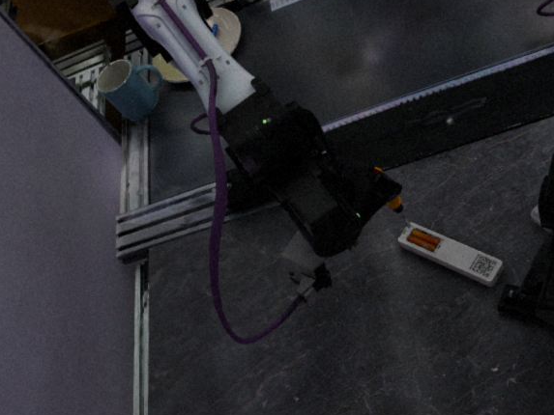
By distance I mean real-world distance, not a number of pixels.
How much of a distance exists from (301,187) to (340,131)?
1.627 feet

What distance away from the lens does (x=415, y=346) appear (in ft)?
2.97

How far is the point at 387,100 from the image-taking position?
1.14m

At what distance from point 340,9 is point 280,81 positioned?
0.19 meters

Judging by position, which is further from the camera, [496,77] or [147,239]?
[147,239]

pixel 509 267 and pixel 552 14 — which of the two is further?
pixel 552 14

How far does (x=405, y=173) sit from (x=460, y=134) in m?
0.10

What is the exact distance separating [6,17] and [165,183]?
14.85 inches

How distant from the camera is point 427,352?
2.936 ft

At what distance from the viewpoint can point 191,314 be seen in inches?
42.34

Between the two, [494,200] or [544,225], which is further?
[494,200]

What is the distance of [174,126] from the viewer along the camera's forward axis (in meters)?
1.31

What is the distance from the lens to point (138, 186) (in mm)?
1266

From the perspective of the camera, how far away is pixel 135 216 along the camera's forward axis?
4.070ft

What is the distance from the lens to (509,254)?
92.1 centimetres

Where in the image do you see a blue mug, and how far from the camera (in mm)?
[137, 106], 1329 mm

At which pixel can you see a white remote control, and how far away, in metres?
[469, 263], 0.914 metres

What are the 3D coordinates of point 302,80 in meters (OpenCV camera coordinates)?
(0.046, -0.231, 1.242)

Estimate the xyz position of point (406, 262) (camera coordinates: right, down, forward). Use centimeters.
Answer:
(18.6, 7.9, 97.6)
